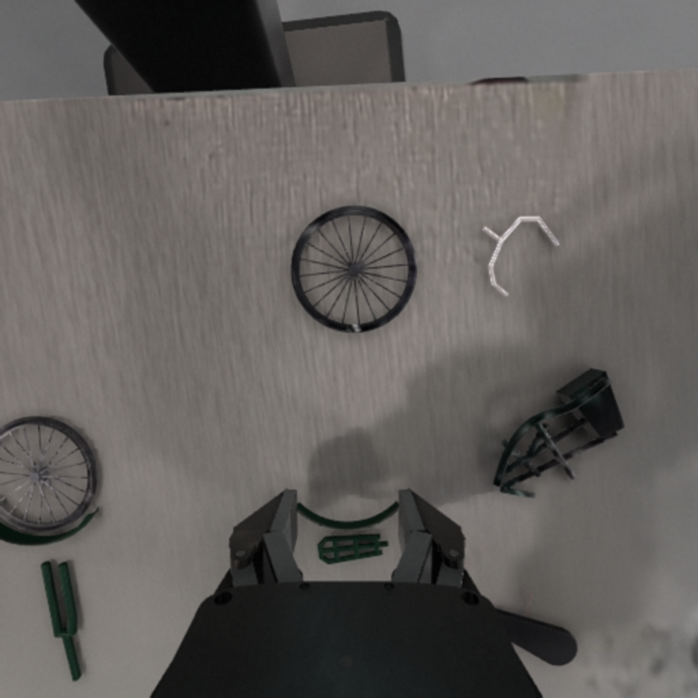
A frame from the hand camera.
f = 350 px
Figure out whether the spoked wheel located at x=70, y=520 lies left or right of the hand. left
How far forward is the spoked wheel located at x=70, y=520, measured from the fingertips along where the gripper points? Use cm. roughly 1.0 cm
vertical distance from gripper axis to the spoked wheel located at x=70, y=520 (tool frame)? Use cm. 1.1 cm down
